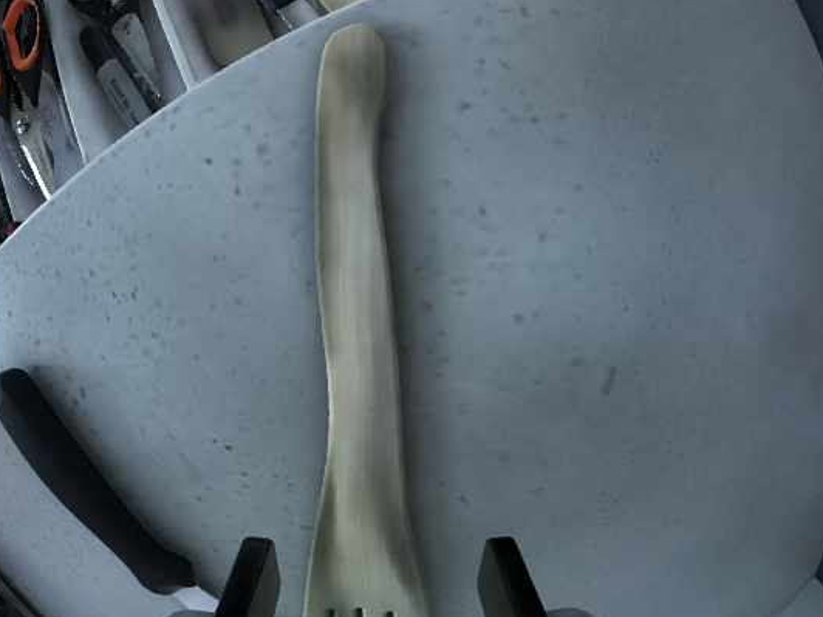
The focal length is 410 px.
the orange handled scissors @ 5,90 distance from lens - 21.0 cm
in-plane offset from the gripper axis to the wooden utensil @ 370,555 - 0.3 cm to the left, 4.5 cm down
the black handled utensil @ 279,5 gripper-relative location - 6.1 cm to the left, 22.3 cm up, 15.8 cm forward
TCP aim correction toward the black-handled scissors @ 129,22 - 19.4 cm to the left, 24.8 cm up
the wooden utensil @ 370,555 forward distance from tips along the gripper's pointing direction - 4.2 cm
